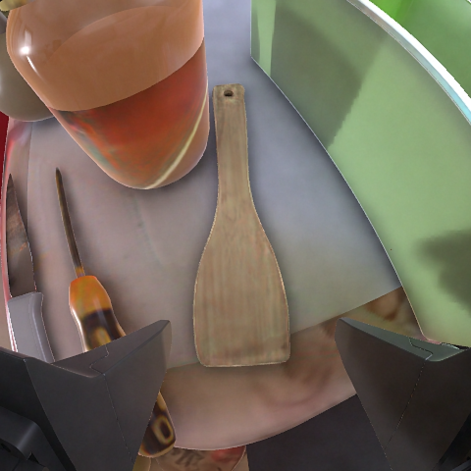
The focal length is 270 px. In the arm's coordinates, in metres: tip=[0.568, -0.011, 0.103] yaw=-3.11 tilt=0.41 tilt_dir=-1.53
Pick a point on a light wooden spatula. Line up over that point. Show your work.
Light wooden spatula: at (236, 323)
Spot straight below the gripper: (248, 326)
Gap right in the image ≈ -0.007 m
Gap up in the image ≈ 0.002 m
Image right, in the arm's axes = (cos(yaw), sin(yaw)) = (cos(-3.11), sin(-3.11)) = (-1.000, -0.032)
Image up, in the arm's axes = (-sin(yaw), cos(yaw)) = (0.032, -1.000)
Move = gap right × image right + gap up × image up = -0.007 × (-1.000, -0.032) + 0.002 × (0.032, -1.000) = (0.007, -0.002) m
New position = tip + move = (0.568, -0.011) + (0.007, -0.002) = (0.575, -0.013) m
Length of the move = √(0.007² + (-0.002)²) = 0.007 m
Lined up before the move (within 0.02 m)? 0.007 < 0.02, so yes
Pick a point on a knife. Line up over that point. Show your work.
Knife: at (28, 328)
Spot straight below the gripper: (248, 326)
Gap right in the image ≈ -0.142 m
Gap up in the image ≈ -0.014 m
Image right, in the arm's axes = (cos(yaw), sin(yaw)) = (cos(-3.11), sin(-3.11)) = (-1.000, -0.032)
Image up, in the arm's axes = (-sin(yaw), cos(yaw)) = (0.032, -1.000)
Move = gap right × image right + gap up × image up = -0.142 × (-1.000, -0.032) + (-0.014) × (0.032, -1.000) = (0.142, 0.019) m
New position = tip + move = (0.568, -0.011) + (0.142, 0.019) = (0.710, 0.008) m
Length of the move = √(0.142² + 0.019²) = 0.143 m
Lined up before the move (within 0.02 m)? 0.143 ≥ 0.02, so no
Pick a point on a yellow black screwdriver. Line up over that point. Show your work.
Yellow black screwdriver: at (92, 297)
Spot straight below the gripper: (248, 326)
Gap right in the image ≈ -0.086 m
Gap up in the image ≈ 0.013 m
Image right, in the arm's axes = (cos(yaw), sin(yaw)) = (cos(-3.11), sin(-3.11)) = (-1.000, -0.032)
Image up, in the arm's axes = (-sin(yaw), cos(yaw)) = (0.032, -1.000)
Move = gap right × image right + gap up × image up = -0.086 × (-1.000, -0.032) + 0.013 × (0.032, -1.000) = (0.086, -0.010) m
New position = tip + move = (0.568, -0.011) + (0.086, -0.010) = (0.654, -0.021) m
Length of the move = √(0.086² + (-0.010)²) = 0.087 m
Lined up before the move (within 0.02 m)? 0.087 ≥ 0.02, so no
